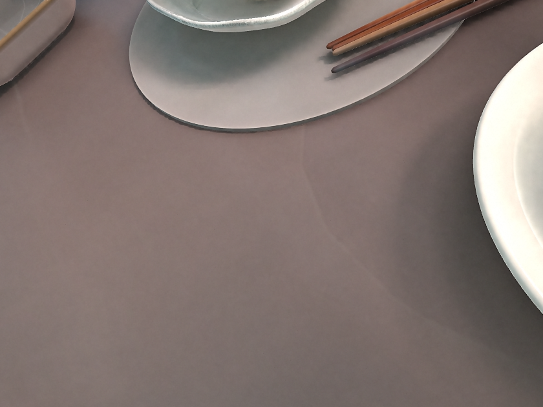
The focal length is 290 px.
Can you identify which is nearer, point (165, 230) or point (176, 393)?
point (176, 393)

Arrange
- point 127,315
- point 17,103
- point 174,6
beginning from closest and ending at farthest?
point 127,315, point 174,6, point 17,103

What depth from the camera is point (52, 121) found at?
305 mm

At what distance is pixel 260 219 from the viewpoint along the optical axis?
0.190m

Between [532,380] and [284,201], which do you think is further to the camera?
[284,201]

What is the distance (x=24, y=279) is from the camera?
228 mm

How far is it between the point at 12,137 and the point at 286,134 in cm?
29.7

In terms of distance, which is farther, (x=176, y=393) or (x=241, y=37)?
(x=241, y=37)

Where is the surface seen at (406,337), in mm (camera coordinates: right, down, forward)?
(67, 66, 140)

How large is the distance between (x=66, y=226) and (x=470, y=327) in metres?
0.279

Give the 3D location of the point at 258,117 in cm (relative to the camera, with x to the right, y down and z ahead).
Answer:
(-0.9, -6.5, 22.1)

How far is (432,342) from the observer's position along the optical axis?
13.7cm

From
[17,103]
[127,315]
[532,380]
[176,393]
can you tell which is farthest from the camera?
[17,103]

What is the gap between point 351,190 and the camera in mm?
179

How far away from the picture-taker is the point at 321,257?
16.9cm

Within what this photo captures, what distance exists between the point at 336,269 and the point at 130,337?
13.2cm

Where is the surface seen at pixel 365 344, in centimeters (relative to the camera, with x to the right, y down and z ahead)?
(4.8, 7.0, 14.5)

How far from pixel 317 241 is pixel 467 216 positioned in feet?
0.272

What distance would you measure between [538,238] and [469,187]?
4.5cm

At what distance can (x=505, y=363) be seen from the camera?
4.94 inches

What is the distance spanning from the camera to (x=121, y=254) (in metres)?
0.211

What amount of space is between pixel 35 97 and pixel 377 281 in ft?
1.302

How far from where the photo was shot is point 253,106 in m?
0.227
